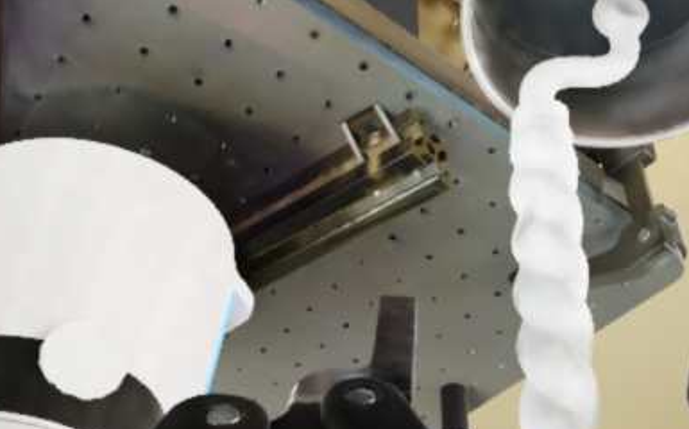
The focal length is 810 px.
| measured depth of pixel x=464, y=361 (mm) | 606 |
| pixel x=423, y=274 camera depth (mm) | 536 |
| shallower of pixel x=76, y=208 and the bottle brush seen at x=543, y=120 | bottle brush seen at x=543, y=120 |
